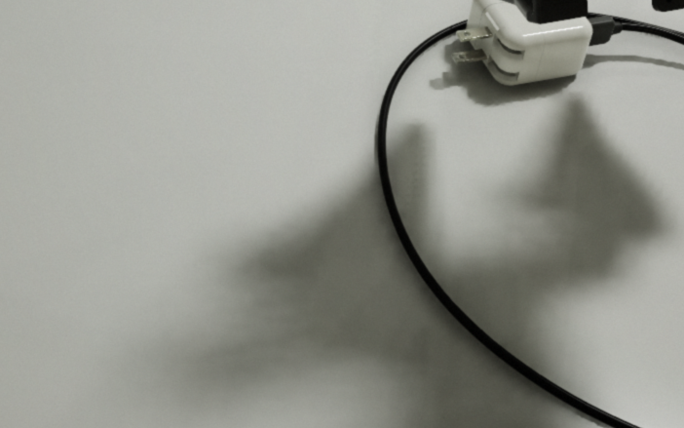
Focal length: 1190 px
- Say how far point (x=169, y=381) is from point (x=632, y=56).
(A) 11.3 inches (B) 7.9 inches
- A
- Say how far point (x=550, y=228) is from point (x=92, y=85).
(A) 4.7 inches (B) 8.1 inches
- B
- Say how far point (x=223, y=312) is from point (x=184, y=5).
(A) 2.4 inches (B) 4.2 inches (C) 1.3 inches (D) 7.4 inches
- D
- Which is the more distant of point (x=169, y=381) and point (x=632, y=56)?
(A) point (x=169, y=381) (B) point (x=632, y=56)
- B
- Tell me the distance between the camera and point (x=184, y=5).
(A) 22.1 inches (B) 11.5 inches
- A
